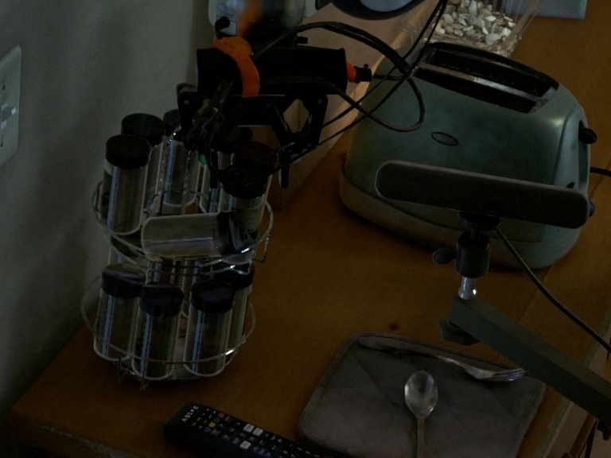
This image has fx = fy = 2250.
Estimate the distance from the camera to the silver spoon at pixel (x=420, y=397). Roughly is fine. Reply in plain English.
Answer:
The depth of the silver spoon at pixel (x=420, y=397) is 2.3 meters.
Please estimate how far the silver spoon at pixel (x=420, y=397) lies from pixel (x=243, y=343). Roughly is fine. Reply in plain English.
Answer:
distance from the silver spoon at pixel (x=420, y=397) to pixel (x=243, y=343) is roughly 0.2 meters
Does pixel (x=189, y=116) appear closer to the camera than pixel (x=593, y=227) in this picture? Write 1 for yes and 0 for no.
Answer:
1
